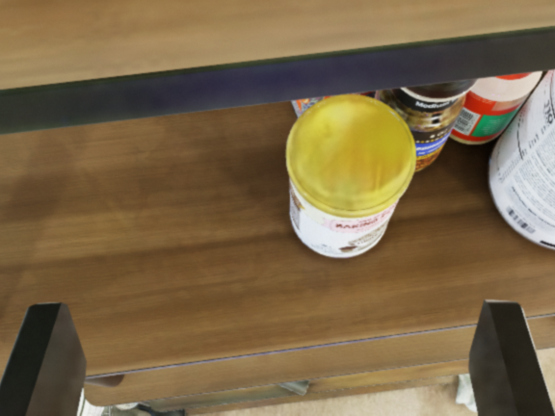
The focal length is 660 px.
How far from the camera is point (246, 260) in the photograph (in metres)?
0.436

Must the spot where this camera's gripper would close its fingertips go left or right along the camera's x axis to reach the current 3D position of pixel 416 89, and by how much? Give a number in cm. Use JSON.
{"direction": "right", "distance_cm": 7.2}

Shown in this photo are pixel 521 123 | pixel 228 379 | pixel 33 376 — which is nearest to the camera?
pixel 33 376

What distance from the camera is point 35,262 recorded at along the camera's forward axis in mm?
440

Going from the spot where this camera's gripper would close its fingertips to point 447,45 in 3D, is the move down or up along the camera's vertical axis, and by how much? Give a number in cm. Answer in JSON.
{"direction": "up", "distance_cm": 3.9}

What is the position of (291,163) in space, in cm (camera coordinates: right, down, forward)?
(0.7, -2.4, 34.8)

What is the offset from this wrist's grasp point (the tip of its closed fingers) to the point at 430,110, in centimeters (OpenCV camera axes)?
(8.6, -7.2, 23.7)

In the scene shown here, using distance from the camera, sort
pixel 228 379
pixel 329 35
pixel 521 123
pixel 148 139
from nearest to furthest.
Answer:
pixel 329 35
pixel 521 123
pixel 148 139
pixel 228 379

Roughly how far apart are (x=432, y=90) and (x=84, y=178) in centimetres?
24.7

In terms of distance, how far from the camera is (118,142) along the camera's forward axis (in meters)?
0.465

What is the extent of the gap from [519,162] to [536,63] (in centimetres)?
31.4

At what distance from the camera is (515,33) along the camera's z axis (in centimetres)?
8.5

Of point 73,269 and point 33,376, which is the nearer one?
point 33,376

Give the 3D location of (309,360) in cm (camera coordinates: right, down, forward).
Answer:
(3.7, 17.5, 75.7)

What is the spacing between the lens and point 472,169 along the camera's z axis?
452 millimetres

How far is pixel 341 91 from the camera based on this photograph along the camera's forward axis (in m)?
0.095

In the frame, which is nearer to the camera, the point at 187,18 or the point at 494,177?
the point at 187,18

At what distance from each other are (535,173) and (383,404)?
1149 millimetres

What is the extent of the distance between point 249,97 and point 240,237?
351 mm

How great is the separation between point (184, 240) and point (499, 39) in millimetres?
370

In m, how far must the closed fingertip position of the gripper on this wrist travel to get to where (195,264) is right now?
0.310

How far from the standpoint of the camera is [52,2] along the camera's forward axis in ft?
0.290

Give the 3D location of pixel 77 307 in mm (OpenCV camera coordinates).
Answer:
(-129, 64, 430)

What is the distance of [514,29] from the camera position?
0.085 meters

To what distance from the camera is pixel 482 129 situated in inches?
16.90

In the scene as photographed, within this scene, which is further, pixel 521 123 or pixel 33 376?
pixel 521 123

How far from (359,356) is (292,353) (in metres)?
0.078
